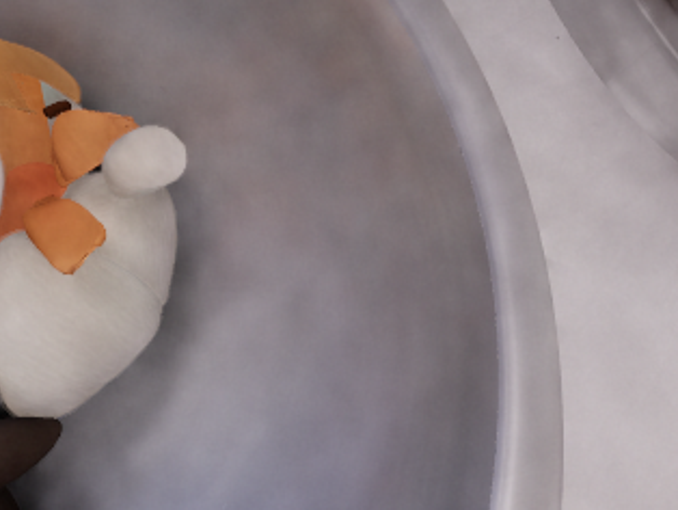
<question>i need the depth for the surface at <324, 76>
(1) 79 mm (2) 54 mm</question>
<answer>(1)</answer>
<question>For this image, is the surface at <480, 39> less than 40 mm away from the camera?
(1) Yes (2) No</question>
<answer>(2)</answer>
<question>Please give distance of the surface at <530, 31> from the surface at <480, 39>.</question>
<answer>15 mm</answer>
<question>Guess how far the surface at <210, 145> is from the lens.
(1) 92 mm (2) 55 mm</question>
<answer>(1)</answer>
<question>Give me the depth of the surface at <512, 109>.
(1) 40 mm (2) 74 mm</question>
<answer>(2)</answer>
<question>depth from camera for the surface at <657, 195>
(1) 50 mm (2) 91 mm</question>
<answer>(2)</answer>
<question>The surface at <530, 31>: more than 100 mm from the lens or not?
(1) Yes (2) No</question>
<answer>(2)</answer>
